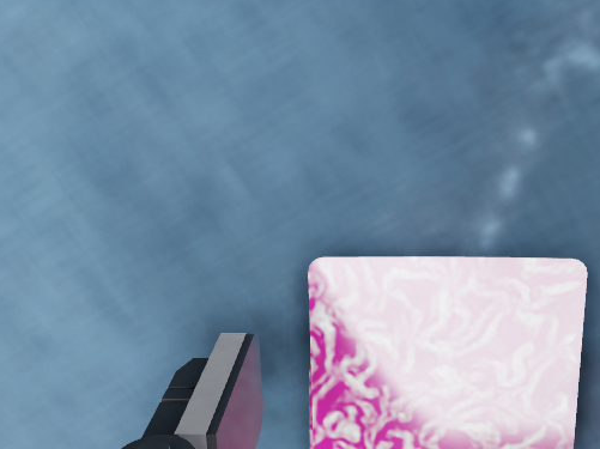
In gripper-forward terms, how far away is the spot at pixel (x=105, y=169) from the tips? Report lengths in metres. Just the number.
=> 0.007
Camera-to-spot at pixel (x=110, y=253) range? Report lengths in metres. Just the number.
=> 0.177
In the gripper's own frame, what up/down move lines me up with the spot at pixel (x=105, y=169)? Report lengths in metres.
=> 0.040 up
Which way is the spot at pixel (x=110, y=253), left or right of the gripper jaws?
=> left
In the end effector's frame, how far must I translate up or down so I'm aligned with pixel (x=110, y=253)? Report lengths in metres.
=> 0.022 up
